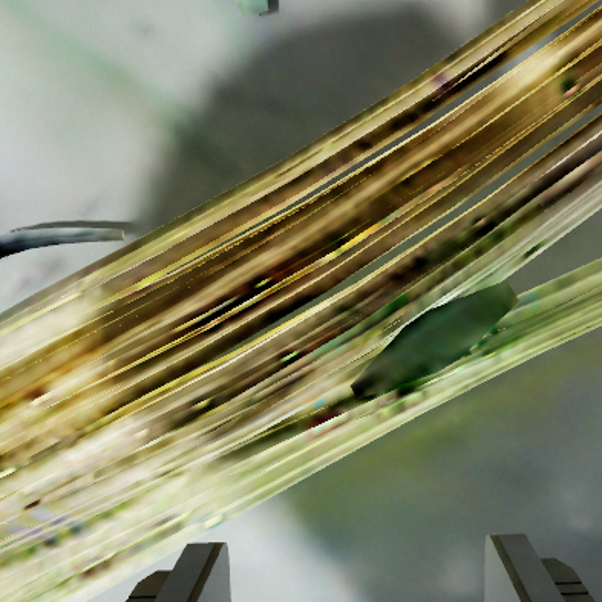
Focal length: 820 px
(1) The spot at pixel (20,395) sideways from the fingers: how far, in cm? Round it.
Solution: About 8 cm to the left, I think.
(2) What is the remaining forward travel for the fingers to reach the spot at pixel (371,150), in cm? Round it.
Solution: That'd be 6 cm.
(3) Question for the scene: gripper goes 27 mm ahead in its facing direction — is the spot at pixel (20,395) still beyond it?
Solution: Yes.
